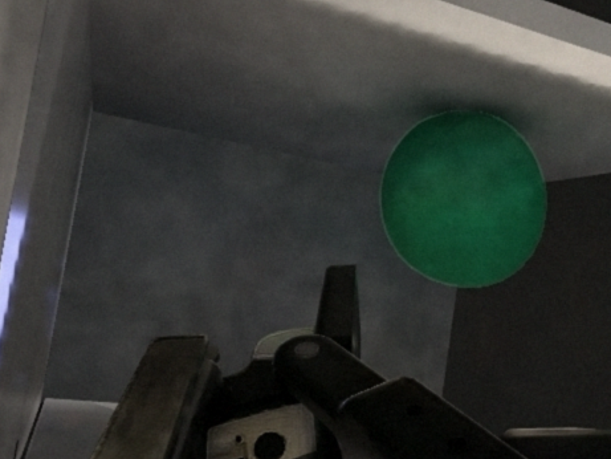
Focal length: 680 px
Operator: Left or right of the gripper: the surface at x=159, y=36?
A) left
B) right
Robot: A
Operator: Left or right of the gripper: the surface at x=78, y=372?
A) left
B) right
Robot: A
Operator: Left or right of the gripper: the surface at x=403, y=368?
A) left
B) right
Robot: A
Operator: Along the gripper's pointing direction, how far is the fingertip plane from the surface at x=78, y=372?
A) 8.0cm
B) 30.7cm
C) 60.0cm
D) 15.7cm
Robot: D
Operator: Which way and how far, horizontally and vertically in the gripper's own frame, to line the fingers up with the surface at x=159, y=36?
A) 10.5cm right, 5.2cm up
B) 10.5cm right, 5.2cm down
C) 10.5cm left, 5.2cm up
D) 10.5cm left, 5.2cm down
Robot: C
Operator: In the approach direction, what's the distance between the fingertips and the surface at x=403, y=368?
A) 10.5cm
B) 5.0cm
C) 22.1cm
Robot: C
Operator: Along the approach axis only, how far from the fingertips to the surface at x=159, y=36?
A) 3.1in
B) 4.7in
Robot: A
